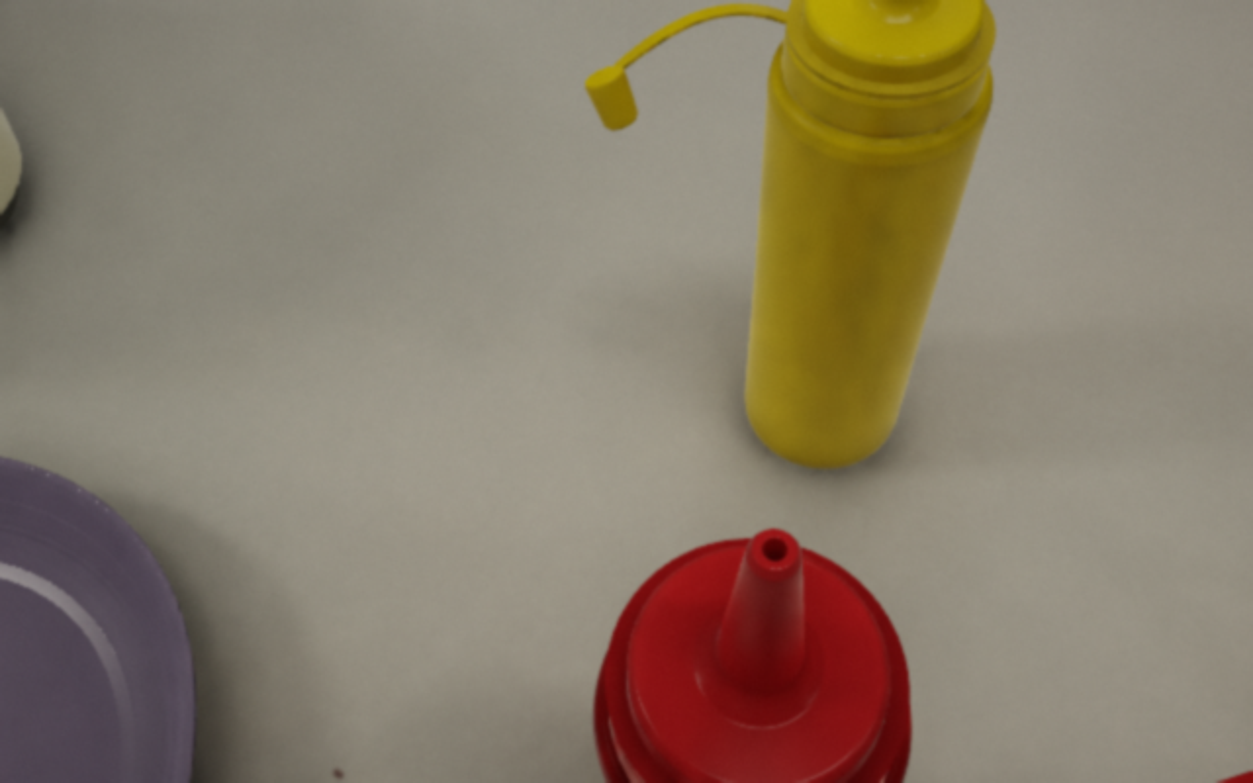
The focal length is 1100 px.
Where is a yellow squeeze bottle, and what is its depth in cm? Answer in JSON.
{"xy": [883, 200], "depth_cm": 23.3}
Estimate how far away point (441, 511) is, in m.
0.333
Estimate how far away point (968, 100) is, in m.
0.222
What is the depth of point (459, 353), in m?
0.365
